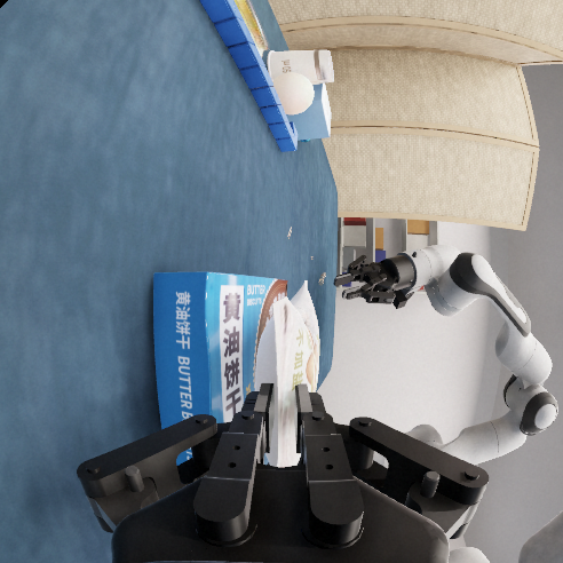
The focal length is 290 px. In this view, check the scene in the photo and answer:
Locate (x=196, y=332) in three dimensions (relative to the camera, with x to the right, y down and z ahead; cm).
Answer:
(-5.0, 2.9, 16.3)

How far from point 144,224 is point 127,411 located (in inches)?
4.48

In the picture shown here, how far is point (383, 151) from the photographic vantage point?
116.6 centimetres

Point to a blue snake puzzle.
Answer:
(253, 74)

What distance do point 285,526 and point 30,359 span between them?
0.12 m

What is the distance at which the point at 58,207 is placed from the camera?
0.10 meters

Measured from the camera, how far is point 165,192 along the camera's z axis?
18.2 cm

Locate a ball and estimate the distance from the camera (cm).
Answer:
[293,102], 33.5 cm

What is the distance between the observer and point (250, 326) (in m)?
0.21

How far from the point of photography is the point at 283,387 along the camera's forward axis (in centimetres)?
13.5

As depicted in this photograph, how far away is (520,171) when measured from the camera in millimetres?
978

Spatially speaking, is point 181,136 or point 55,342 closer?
point 55,342

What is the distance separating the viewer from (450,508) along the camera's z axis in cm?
5.5

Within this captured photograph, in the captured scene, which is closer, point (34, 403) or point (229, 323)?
point (34, 403)

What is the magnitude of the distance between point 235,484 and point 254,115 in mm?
363

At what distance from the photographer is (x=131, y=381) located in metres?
0.15

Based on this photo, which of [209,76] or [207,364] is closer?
[207,364]

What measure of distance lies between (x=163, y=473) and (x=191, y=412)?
9.0cm

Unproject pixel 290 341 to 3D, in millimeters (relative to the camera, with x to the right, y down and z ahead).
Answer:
(4, 29, 138)
